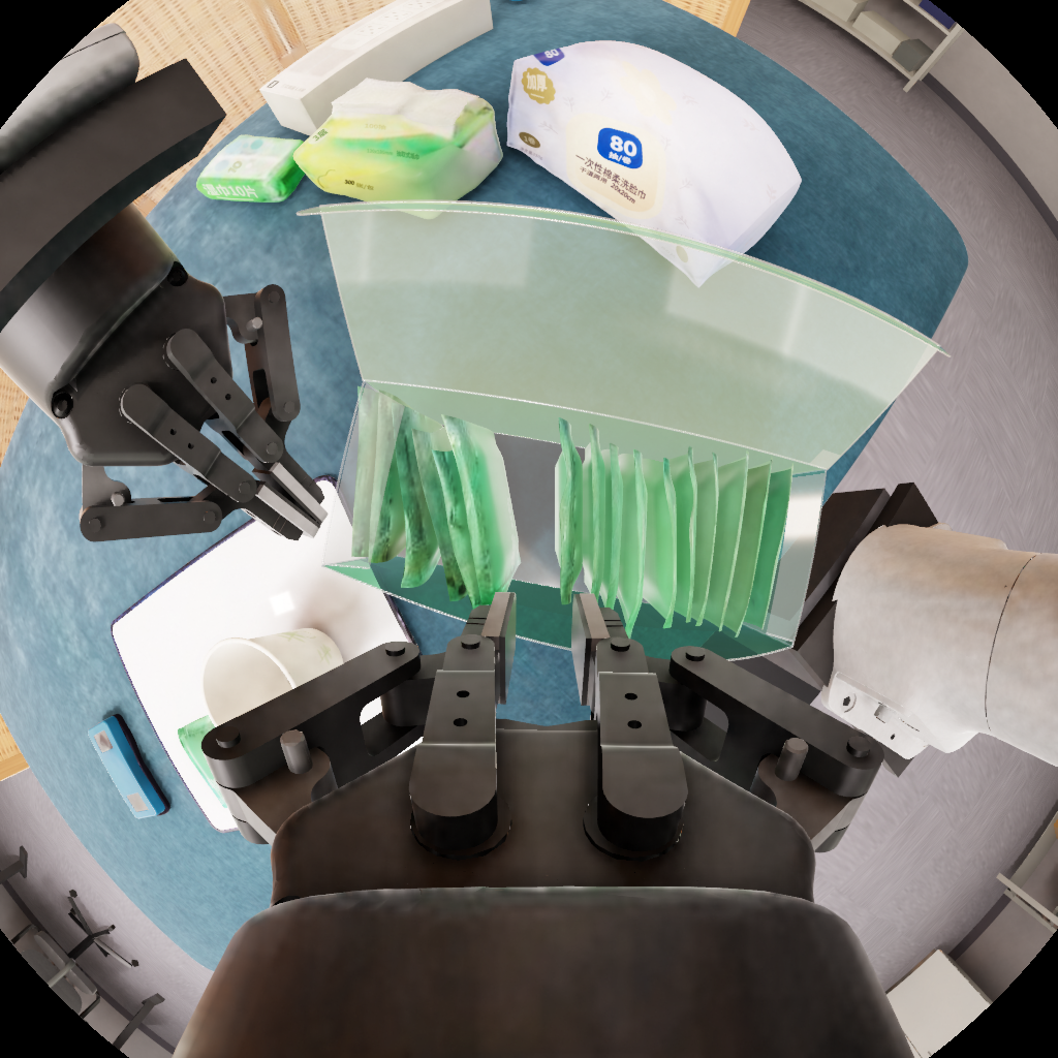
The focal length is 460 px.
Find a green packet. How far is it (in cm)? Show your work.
Location: (564, 551)
Edge pixels: (568, 422), (568, 604)
Apparent size = 604 - 422 = 182 px
Real size ≈ 8.8 cm
Distance from the camera = focal length * real size / apparent size = 460 * 8.8 / 182 = 22.2 cm
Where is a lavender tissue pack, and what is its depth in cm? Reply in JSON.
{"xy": [613, 145], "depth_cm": 21.7}
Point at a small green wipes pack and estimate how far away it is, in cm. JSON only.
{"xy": [240, 160], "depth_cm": 26.2}
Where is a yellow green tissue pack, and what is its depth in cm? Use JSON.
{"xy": [460, 149], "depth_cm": 24.3}
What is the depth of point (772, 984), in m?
0.01
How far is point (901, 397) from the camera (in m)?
1.03
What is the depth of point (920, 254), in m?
0.28
